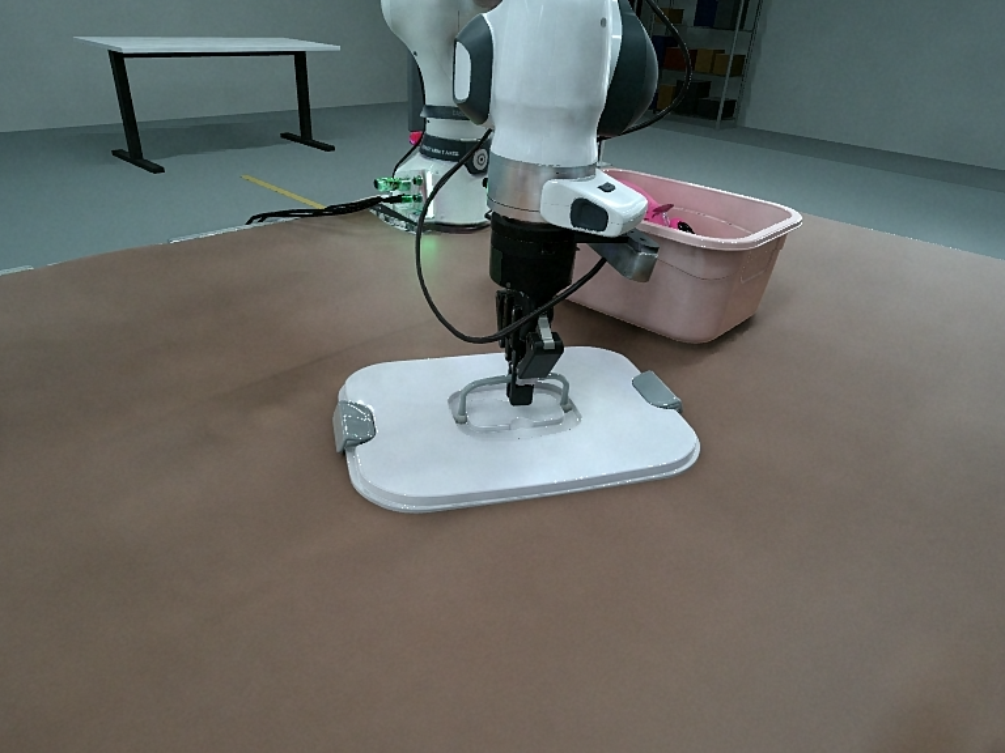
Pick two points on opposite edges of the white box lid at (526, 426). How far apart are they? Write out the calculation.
Real size ~ 33.4 cm
Edges: (335, 443), (680, 414)
Size in the image = sqrt((680 - 335)**2 + (443 - 414)**2) = 346 px
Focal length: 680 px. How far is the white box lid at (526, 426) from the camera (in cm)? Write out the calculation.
Depth = focal length * real size / size in the image = 680 * 33.4 / 346 = 65.6 cm
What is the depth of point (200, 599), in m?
0.463
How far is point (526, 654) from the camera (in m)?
0.439
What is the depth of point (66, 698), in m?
0.394
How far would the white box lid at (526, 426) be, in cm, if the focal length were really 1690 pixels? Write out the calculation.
Depth = focal length * real size / size in the image = 1690 * 33.4 / 346 = 163.1 cm
